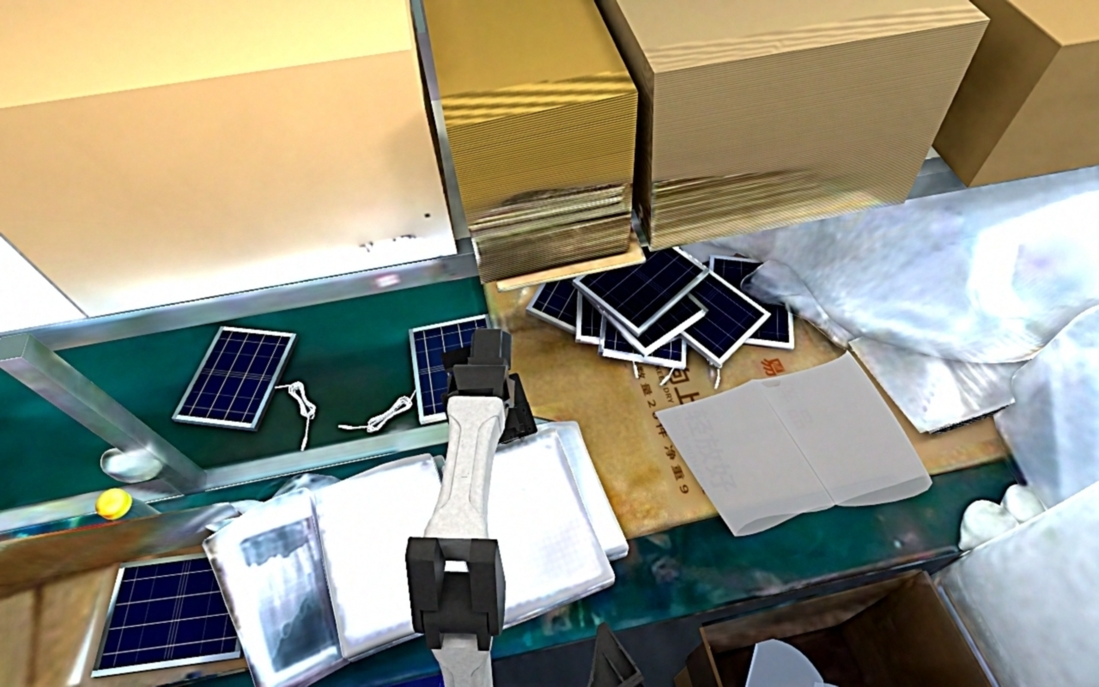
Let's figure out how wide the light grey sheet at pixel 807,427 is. 261 millimetres
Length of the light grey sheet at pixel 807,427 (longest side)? 381 millimetres
